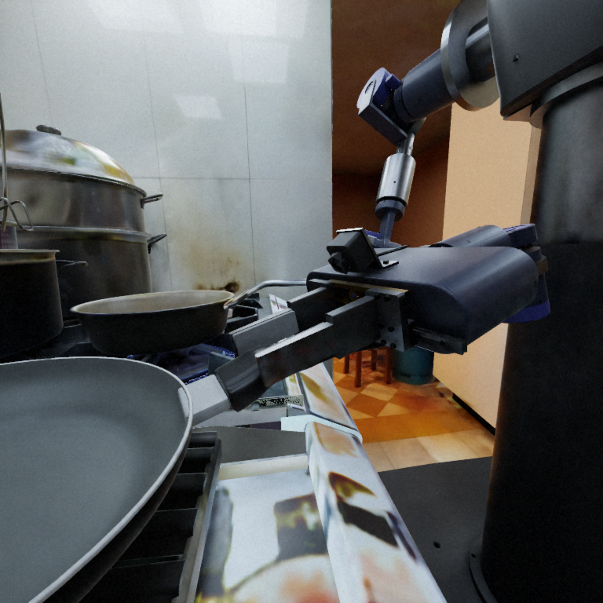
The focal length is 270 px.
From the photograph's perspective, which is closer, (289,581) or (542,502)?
(289,581)

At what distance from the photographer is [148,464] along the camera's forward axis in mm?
143

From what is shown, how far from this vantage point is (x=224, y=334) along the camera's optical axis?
15.34 inches

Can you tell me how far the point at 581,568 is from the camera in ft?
1.161

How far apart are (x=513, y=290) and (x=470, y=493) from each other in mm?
725

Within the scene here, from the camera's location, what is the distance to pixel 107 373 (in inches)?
7.61

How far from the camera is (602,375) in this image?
1.022ft

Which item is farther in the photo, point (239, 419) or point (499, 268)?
point (239, 419)

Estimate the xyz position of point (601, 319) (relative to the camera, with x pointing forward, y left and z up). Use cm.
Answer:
(30.5, -33.7, -2.0)

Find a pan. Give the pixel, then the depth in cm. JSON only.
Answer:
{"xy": [181, 321], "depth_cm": 31.2}

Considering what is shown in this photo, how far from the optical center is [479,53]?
18.23 inches

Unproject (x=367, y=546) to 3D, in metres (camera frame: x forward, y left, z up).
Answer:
(0.147, -0.036, -0.133)

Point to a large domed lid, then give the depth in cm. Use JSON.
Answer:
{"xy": [20, 142], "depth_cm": 46.3}

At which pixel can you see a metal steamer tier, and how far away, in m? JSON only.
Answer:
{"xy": [79, 196], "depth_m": 0.502}

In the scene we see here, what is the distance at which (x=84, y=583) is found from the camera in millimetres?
73

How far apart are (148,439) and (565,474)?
0.486 meters

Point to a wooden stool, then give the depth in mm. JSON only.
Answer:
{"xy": [358, 384], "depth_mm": 1967}

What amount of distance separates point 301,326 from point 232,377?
7.2 cm

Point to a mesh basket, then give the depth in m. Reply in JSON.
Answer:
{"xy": [9, 226], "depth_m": 0.333}

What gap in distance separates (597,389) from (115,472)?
1.558 ft

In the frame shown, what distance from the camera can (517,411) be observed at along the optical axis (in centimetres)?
38.8

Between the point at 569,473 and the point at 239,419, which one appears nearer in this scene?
the point at 239,419
